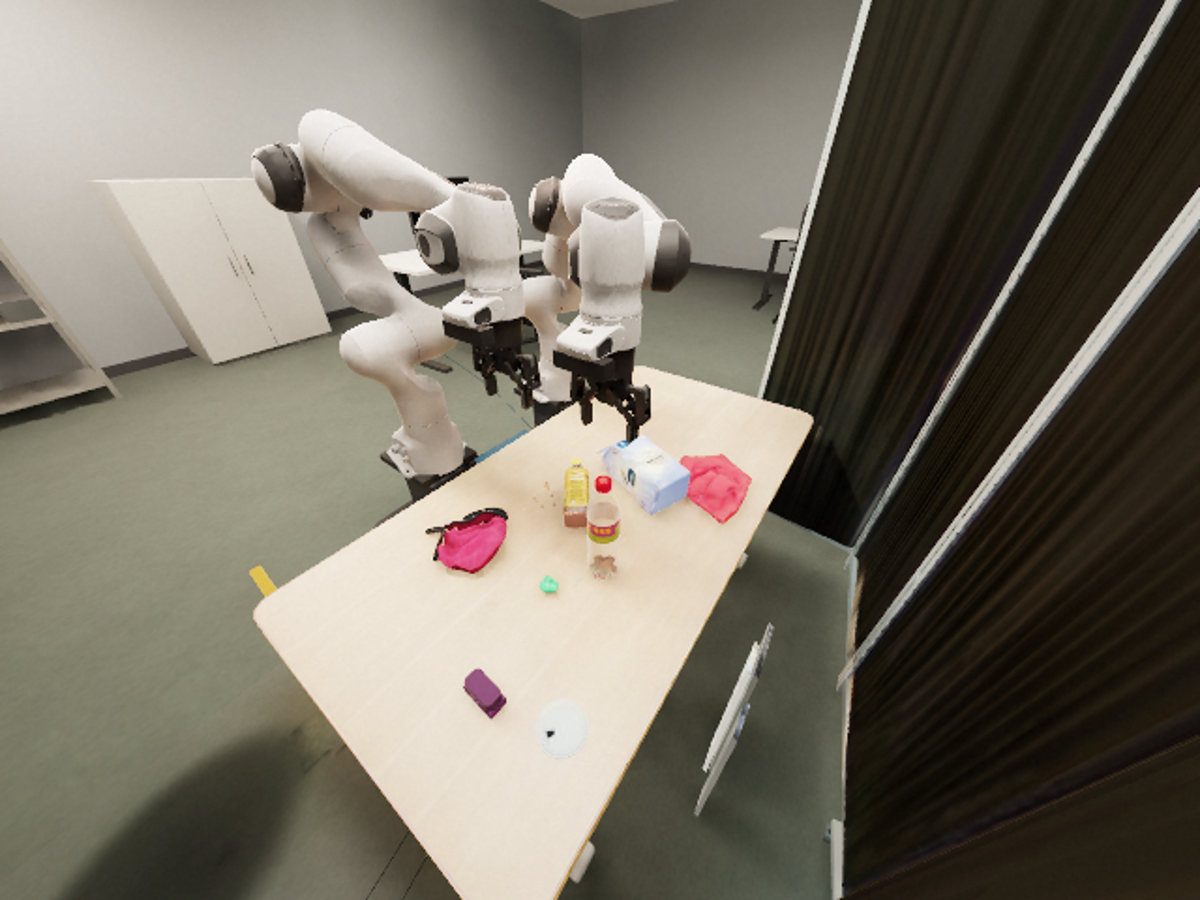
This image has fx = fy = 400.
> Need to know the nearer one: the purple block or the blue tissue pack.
the purple block
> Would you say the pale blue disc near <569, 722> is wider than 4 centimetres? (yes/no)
yes
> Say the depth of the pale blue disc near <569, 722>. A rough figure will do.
58 centimetres
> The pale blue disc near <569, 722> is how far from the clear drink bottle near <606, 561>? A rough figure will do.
26 centimetres
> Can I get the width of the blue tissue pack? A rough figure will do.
13 centimetres
